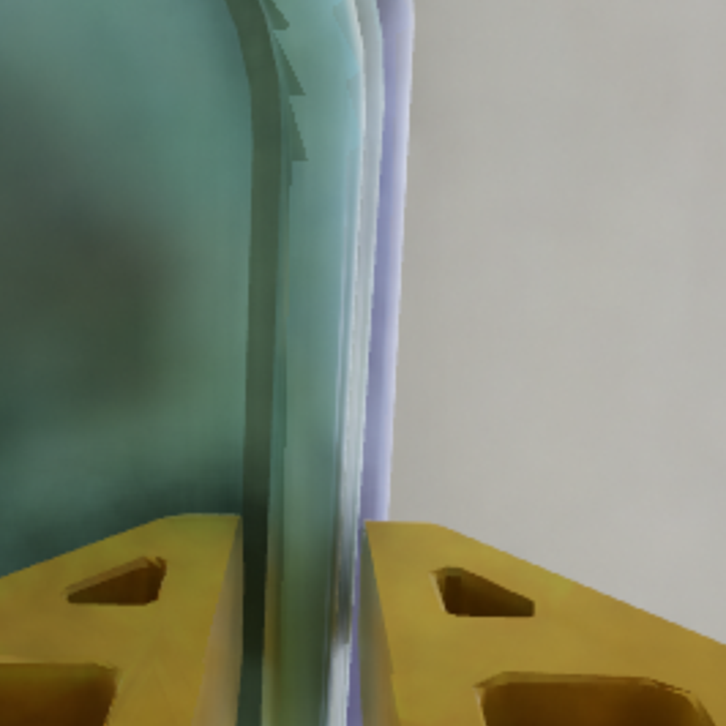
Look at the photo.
Prompt: 1.3 in: is the spot at (9,694) farther than that from the camera?
(A) Yes
(B) No
Response: A

Prompt: At what distance from the camera does the spot at (77,506) appear?
(A) 6 in
(B) 4 in
Response: B

Prompt: What depth does the camera see the spot at (167,645) at?
(A) 6 in
(B) 3 in
Response: B

Prompt: Estimate the distance that separates the spot at (167,645) and the spot at (216,361). (Unit: inches) Round it.
Response: 1 in

Prompt: Estimate the camera's range to the spot at (80,678).
(A) 5 in
(B) 2 in
(C) 10 in
(D) 3 in
Response: D

Prompt: What's the camera's distance to the spot at (465,571)?
(A) 7 in
(B) 3 in
Response: B

Prompt: Give me the range from the camera to the spot at (216,361).
(A) 2 in
(B) 6 in
(C) 4 in
Response: C

